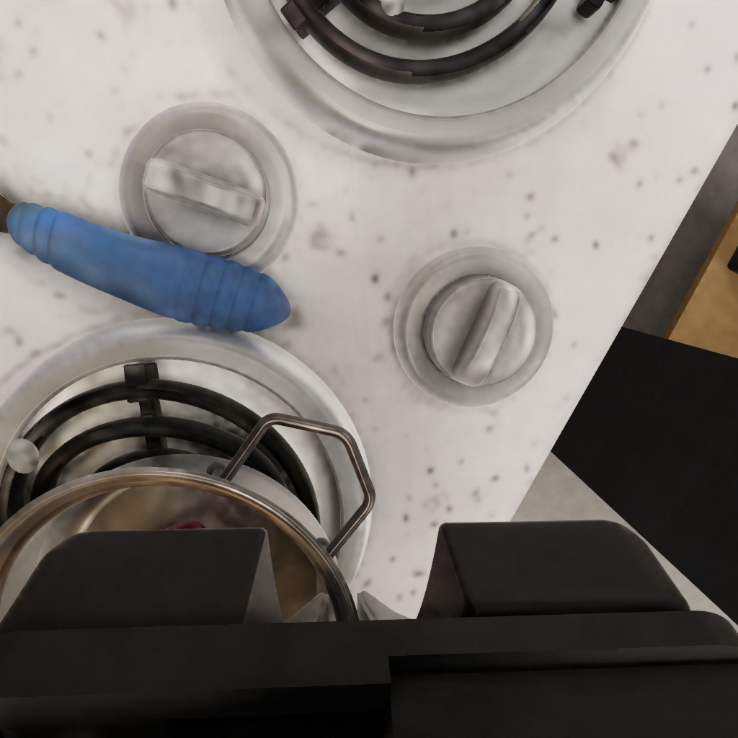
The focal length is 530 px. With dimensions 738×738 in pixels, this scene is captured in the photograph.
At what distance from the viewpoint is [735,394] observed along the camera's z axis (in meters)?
0.357

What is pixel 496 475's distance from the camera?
0.636ft

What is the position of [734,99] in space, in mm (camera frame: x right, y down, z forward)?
(117, -86, 170)

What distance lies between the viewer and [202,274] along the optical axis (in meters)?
0.154

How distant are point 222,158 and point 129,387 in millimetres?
72

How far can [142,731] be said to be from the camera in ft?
0.122

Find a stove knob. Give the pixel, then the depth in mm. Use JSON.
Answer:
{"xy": [219, 183], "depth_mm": 147}

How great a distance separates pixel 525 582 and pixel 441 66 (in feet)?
0.466

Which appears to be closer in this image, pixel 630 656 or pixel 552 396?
pixel 630 656

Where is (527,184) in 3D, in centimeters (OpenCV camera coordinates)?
(5.1, -5.9, 17.2)

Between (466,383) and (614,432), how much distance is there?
34.3 cm

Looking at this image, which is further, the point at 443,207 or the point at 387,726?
the point at 443,207

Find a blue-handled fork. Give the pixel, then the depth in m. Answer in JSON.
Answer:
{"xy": [166, 287], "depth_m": 0.153}

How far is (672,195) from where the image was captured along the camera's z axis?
0.577 feet

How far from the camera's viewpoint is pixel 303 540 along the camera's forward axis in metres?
0.132

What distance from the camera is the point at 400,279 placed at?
0.176 metres

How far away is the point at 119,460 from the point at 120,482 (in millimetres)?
42

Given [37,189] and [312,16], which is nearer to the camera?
[312,16]

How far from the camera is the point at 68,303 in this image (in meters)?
0.170
